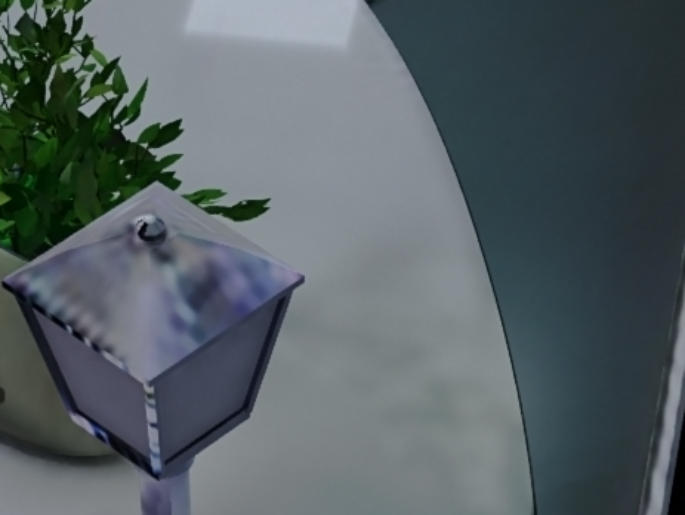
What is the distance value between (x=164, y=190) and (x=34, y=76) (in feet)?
0.482

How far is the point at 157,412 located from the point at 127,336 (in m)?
0.029

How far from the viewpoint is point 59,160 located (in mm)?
1332

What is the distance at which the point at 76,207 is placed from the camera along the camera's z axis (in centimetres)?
135.2

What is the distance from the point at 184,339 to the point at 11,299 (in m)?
0.196

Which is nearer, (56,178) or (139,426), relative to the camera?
(139,426)

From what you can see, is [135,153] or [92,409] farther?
[135,153]

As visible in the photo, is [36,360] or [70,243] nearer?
[70,243]

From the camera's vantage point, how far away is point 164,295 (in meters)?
1.208

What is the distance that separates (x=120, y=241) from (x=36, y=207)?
0.523 ft

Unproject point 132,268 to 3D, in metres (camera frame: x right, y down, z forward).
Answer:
(-0.068, 0.004, 1.214)

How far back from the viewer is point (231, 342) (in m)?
1.233

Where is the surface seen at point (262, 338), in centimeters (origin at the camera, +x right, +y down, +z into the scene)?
(-2.7, 2.7, 124.9)

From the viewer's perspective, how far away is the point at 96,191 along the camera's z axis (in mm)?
1331

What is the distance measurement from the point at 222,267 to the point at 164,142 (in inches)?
6.91

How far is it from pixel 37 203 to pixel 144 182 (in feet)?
0.133

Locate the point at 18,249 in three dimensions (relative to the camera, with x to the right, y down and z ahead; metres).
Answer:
(-0.120, -0.003, 1.382)

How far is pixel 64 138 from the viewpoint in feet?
4.425

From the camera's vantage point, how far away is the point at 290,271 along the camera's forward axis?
1.232 metres

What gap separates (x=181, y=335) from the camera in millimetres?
1207

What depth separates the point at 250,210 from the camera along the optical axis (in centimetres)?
138.5
